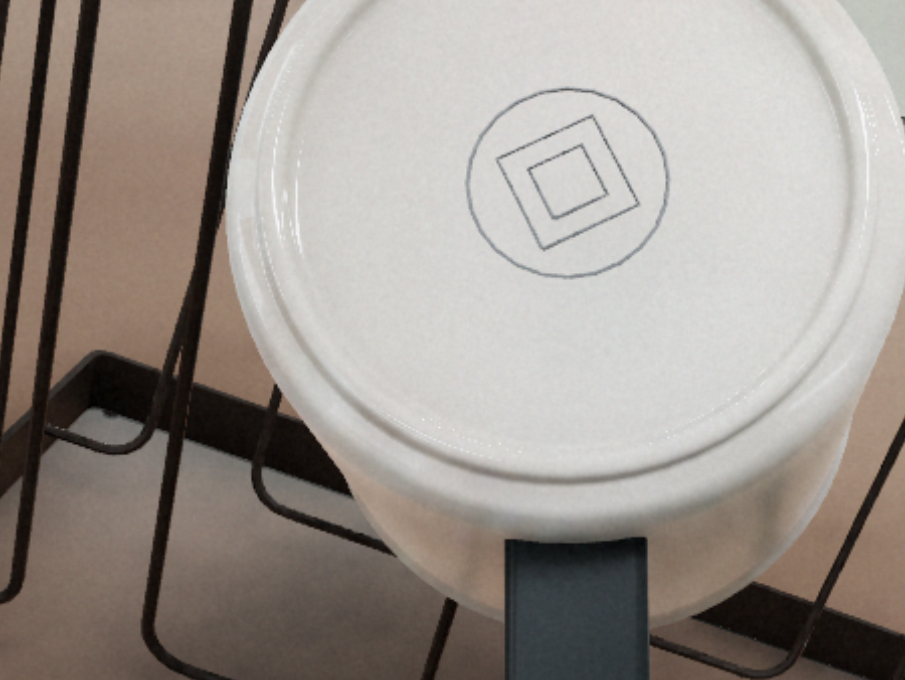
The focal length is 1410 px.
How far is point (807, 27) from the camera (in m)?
0.170
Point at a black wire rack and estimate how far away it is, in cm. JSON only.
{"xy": [29, 634], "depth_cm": 27.0}
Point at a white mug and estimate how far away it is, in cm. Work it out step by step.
Position in the image: (676, 324)
Opposite edges: (284, 393), (862, 393)
Size in the image = 862 - 284 = 578 px
Physical size ~ 6.8 cm
Distance from the camera = focal length * physical size / size in the image = 1410 * 6.8 / 578 = 16.6 cm
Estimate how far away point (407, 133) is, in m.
0.170
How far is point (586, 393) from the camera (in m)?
0.164
